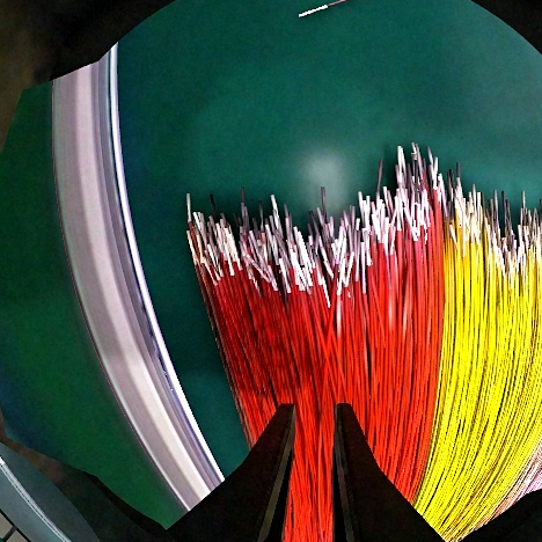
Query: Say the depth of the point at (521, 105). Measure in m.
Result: Approximately 0.085 m
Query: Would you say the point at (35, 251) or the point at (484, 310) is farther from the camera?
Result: The point at (35, 251)
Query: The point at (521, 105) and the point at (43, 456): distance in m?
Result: Approximately 0.166 m
